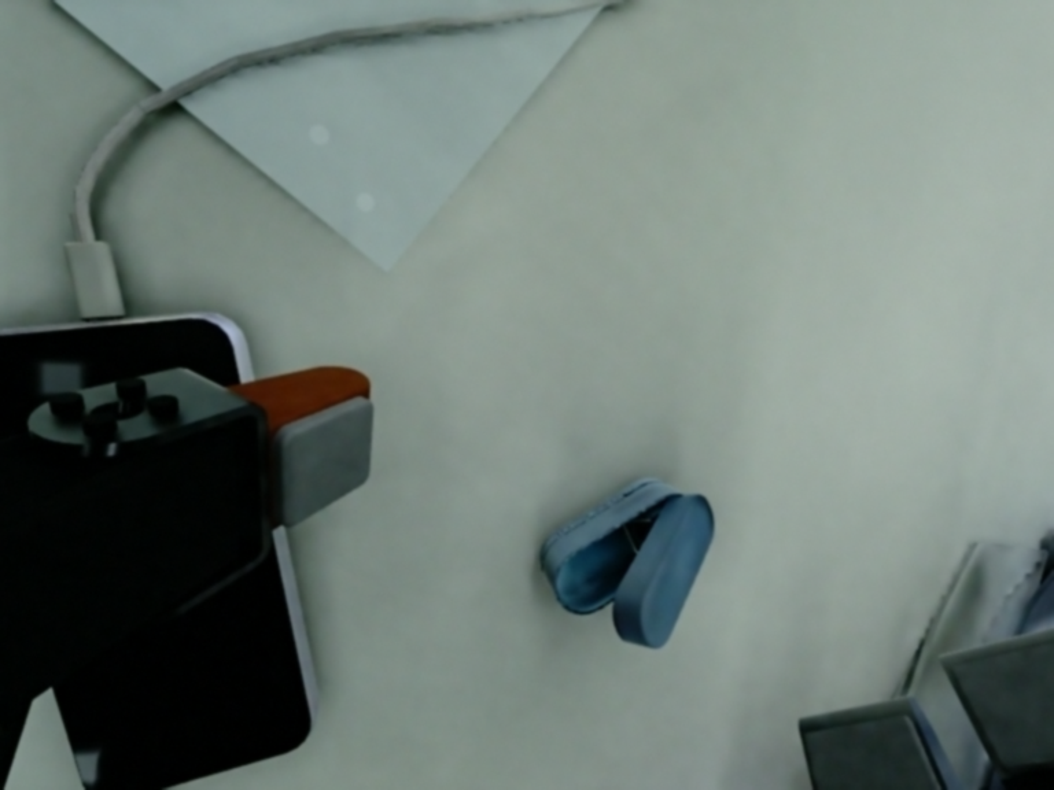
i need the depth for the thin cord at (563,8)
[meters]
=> roughly 0.172 m
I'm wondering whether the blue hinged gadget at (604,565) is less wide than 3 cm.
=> no
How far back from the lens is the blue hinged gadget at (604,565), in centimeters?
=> roughly 20.6 cm
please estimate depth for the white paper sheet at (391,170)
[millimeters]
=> roughly 169 mm
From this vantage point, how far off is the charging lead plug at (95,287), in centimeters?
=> roughly 14.3 cm
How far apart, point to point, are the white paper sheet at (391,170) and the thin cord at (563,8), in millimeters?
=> roughly 82 mm
